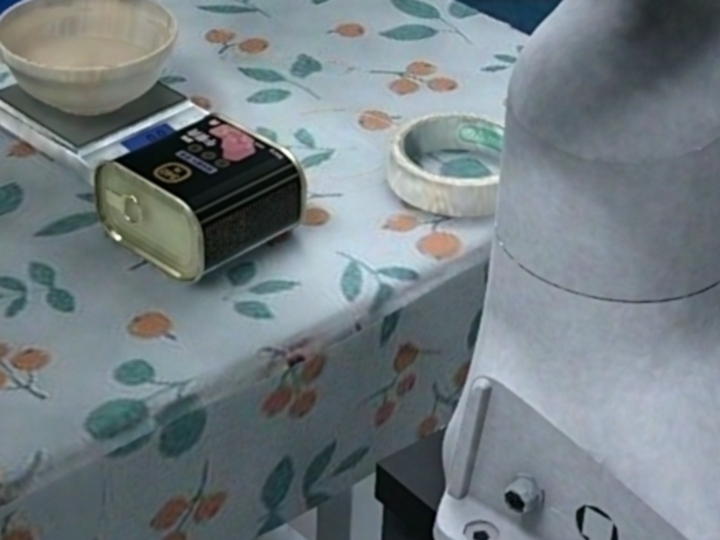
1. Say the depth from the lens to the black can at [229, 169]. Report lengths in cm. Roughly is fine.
98 centimeters.
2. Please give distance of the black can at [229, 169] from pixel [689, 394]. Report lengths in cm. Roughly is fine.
36 centimeters.
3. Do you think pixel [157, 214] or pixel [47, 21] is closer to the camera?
Pixel [157, 214].
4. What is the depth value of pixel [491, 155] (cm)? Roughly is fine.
111 centimeters.
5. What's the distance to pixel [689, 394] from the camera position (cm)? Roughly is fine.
73 centimeters.
